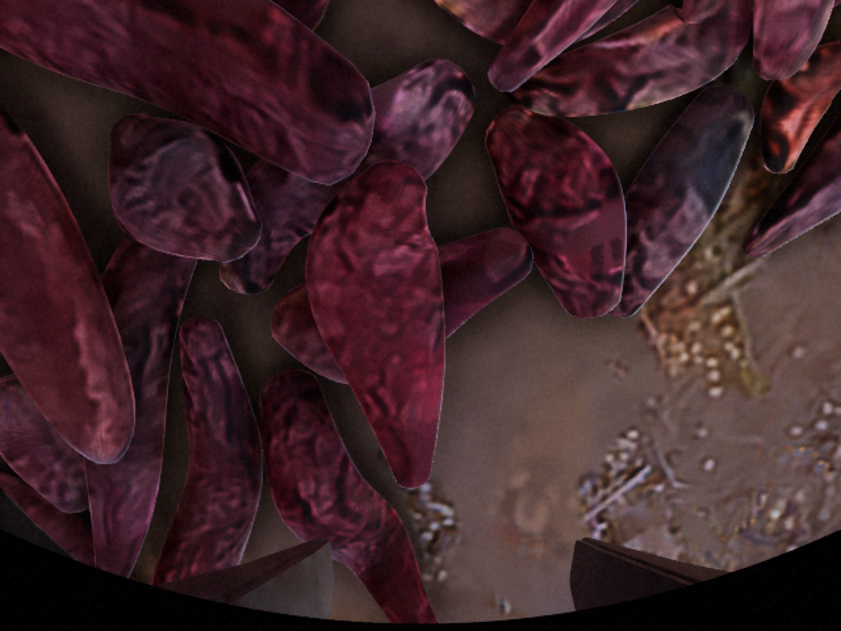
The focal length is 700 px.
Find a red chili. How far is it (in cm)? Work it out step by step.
Location: (392, 303)
Edges: (360, 173), (399, 486)
Apparent size = √((399 − 360)² + (486 − 173)²) = 315 px
Actual size ≈ 8.3 cm
Depth = focal length × actual size ÷ apparent size = 700 × 8.3 ÷ 315 = 18.4 cm
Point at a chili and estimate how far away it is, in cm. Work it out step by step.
Location: (820, 179)
Edges: (790, 180), (836, 214)
Apparent size = √((836 − 790)² + (214 − 180)²) = 57 px
Actual size ≈ 1.6 cm
Depth = focal length × actual size ÷ apparent size = 700 × 1.6 ÷ 57 = 19.6 cm
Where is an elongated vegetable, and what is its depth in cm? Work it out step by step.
Location: (676, 170)
Edges: (634, 178), (708, 224)
Apparent size = √((708 − 634)² + (224 − 178)²) = 87 px
Actual size ≈ 2.4 cm
Depth = focal length × actual size ÷ apparent size = 700 × 2.4 ÷ 87 = 19.3 cm
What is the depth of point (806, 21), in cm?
16.2
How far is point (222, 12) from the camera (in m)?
0.16
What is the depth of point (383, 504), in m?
0.22
